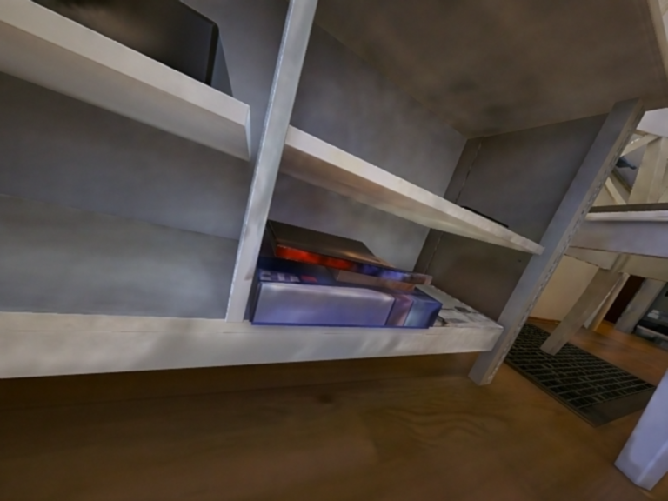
i need the depth for the white chair at pixel (597, 238)
In cm, please. Round it.

46cm.

How do the spot at (504, 11) and the spot at (10, 470) compare, which is closer to the camera?

The spot at (10, 470).

The spot at (38, 282) vs the spot at (645, 452): is the first one nearer the camera? (yes/no)

Yes.

What's the camera depth reading for the spot at (638, 115)? In cm, please. Round it.

34cm.

Quick one: depth of the spot at (537, 336)? In cm, please. Round it.

95cm.

In three-dimensional space, how far apart are the white chair at pixel (597, 238) and the spot at (472, 269)? In cm, please. Round it.

27cm.

Please report the distance between the lens and the spot at (472, 269). In cm, please. Round it.

53cm.

